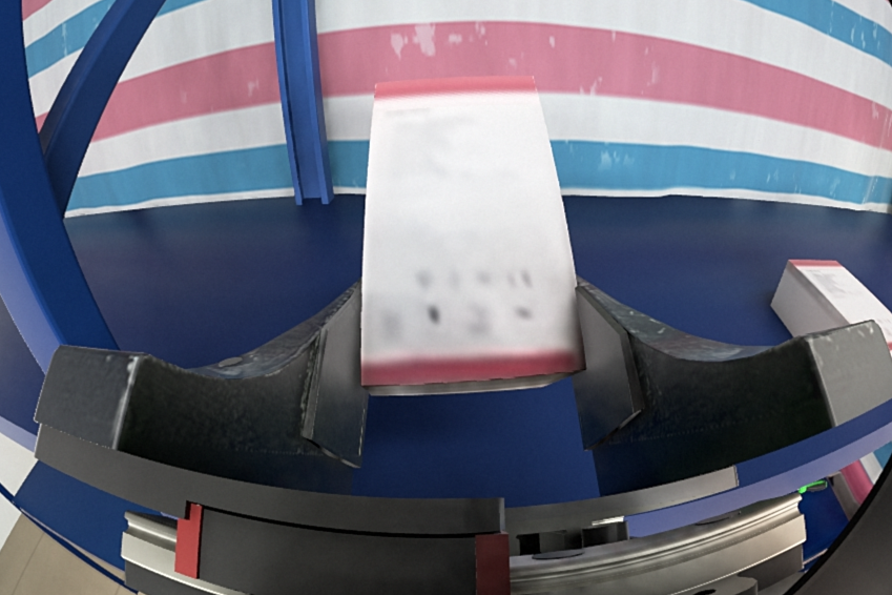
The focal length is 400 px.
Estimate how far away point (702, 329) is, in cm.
25.5
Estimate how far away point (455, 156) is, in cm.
14.5
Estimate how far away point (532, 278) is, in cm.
12.7
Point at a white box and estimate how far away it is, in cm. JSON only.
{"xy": [451, 231], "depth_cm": 13.4}
